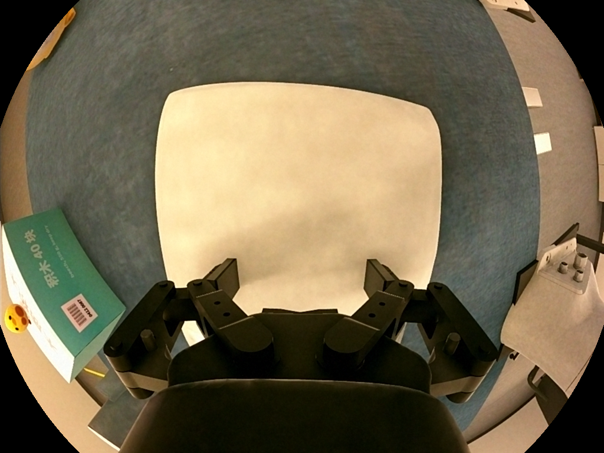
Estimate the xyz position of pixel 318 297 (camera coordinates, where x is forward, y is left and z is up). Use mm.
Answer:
(143, -11, -48)

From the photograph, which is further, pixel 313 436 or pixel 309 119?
pixel 309 119

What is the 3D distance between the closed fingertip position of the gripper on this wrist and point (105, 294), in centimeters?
22.2

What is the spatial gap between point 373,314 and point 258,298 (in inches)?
3.71

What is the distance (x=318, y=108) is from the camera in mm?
115

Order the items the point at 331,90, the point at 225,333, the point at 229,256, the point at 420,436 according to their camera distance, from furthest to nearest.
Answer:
the point at 229,256 > the point at 331,90 > the point at 225,333 > the point at 420,436

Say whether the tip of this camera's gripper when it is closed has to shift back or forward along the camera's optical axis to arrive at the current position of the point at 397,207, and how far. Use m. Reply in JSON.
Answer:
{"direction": "back", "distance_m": 0.023}

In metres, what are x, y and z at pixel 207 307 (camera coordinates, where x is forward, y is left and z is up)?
(0.072, 0.035, -0.030)

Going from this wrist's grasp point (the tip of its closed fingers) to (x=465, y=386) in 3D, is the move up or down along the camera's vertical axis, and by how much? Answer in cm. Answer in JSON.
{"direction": "down", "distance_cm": 2.7}

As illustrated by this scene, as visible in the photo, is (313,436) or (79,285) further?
(79,285)

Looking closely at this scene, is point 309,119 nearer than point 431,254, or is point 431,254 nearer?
point 309,119

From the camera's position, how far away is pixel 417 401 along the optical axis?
22 mm

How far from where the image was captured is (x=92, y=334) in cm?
12.2

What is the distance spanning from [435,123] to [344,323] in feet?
0.469

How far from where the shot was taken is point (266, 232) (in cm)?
13.3

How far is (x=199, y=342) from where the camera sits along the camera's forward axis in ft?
0.202

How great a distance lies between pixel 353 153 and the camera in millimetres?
122

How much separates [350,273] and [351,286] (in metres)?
0.010

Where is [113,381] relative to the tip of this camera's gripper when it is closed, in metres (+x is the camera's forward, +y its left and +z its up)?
(0.022, 0.273, -0.196)

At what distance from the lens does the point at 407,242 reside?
5.29 inches

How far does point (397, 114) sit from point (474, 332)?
0.409ft

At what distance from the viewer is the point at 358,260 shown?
137mm

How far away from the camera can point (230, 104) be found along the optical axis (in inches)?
4.48

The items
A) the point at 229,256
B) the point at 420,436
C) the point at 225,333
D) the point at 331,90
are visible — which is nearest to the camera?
the point at 420,436

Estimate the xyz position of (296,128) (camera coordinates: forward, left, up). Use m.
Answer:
(0.118, 0.003, 0.057)

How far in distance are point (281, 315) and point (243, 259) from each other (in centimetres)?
6.6

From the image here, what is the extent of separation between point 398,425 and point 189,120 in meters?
0.159
